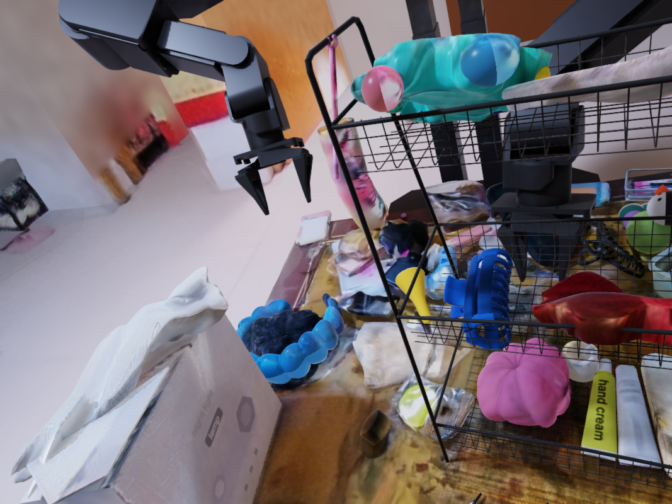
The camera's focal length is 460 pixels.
Prompt: Depth comparison between the pink ribbed ball at (533, 380) and the black wire rack at (339, 140): which is farther?
Response: The pink ribbed ball.

Prompt: How far does the white box at (167, 416) sit from the surface at (412, 166)? Round it.
Response: 13in.

Prompt: Estimate the true distance between the pink ribbed ball at (533, 380) and the black wire rack at (339, 140). Round it.
Response: 13in.

Prompt: Between the surface at (518, 171) and the surface at (253, 72), what's closest to the camera?
Response: The surface at (518, 171).

Prompt: Is the white box at (167, 416) at less than 9.4in from the camera? Return a boolean.
Response: False

Prompt: Check whether the distance from the camera to the surface at (561, 57) is below 10in. Return a boolean.
Response: False

Prompt: Along the viewing direction, how far away is the surface at (118, 349)? Round it.
Response: 17in.

Prompt: The surface at (518, 171) is how far from the surface at (664, 65)? Round it.
Response: 10in.

